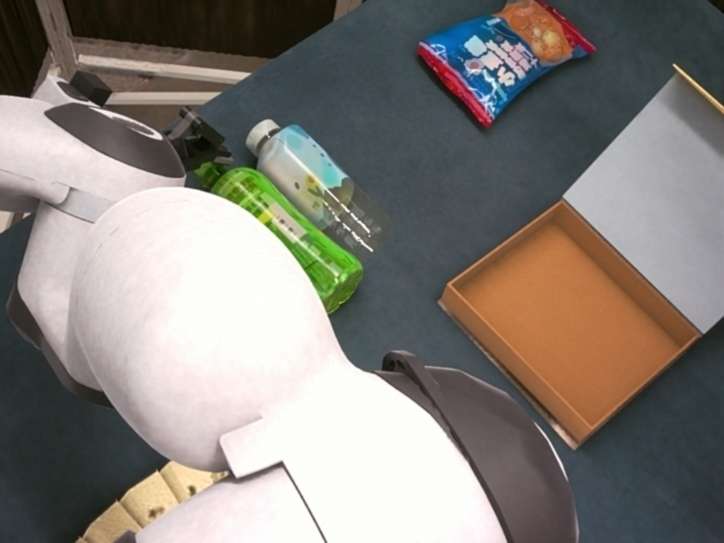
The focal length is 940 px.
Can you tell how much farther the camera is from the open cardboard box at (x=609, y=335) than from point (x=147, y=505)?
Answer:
5.5 in
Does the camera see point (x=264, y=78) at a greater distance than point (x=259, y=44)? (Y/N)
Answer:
N
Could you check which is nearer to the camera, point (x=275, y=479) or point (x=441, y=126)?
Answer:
point (x=275, y=479)
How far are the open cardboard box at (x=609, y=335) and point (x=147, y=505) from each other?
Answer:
19.3 in
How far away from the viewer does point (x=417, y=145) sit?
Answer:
41.8 in
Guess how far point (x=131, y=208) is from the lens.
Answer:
18.0 in
